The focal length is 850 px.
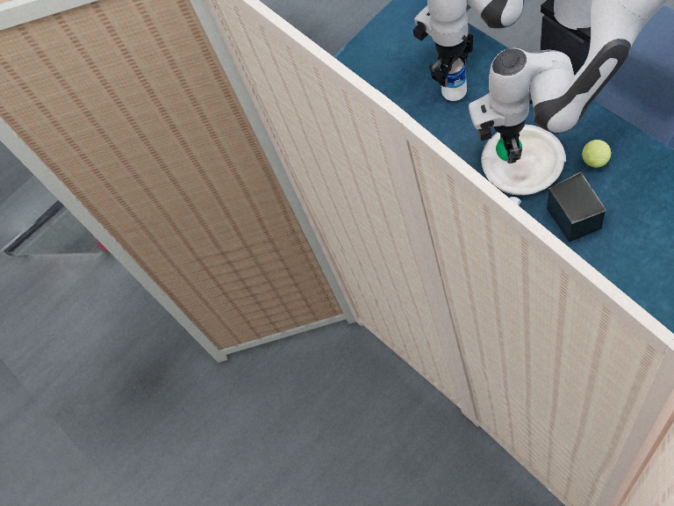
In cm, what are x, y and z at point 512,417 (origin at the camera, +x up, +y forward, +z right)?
(-40.3, 207.9, 43.1)

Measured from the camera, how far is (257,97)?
5.295ft

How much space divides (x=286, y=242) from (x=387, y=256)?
49.9 centimetres

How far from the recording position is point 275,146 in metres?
1.79

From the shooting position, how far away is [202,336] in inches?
103.17

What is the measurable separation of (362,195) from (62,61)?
1.874ft

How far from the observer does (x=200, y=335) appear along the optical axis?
2.60 m

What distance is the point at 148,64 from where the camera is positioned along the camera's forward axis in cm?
150.3

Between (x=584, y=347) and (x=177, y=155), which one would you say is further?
(x=177, y=155)

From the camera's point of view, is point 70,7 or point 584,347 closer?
point 584,347

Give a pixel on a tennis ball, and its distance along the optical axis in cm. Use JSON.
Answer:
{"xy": [596, 155], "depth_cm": 203.0}

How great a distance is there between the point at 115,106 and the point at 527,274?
85.4 cm

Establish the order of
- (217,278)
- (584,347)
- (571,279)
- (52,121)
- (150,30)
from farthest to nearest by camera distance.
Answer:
(217,278) > (52,121) > (150,30) > (584,347) > (571,279)

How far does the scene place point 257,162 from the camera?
6.102ft

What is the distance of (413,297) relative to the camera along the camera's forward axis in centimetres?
189.4

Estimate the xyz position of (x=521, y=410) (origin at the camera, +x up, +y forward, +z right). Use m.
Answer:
(-0.355, 1.914, 0.417)

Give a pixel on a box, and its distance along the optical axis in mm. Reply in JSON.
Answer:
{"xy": [572, 220], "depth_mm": 1925}

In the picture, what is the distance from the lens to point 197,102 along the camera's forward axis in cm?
162.7

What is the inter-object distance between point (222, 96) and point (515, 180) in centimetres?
82.4
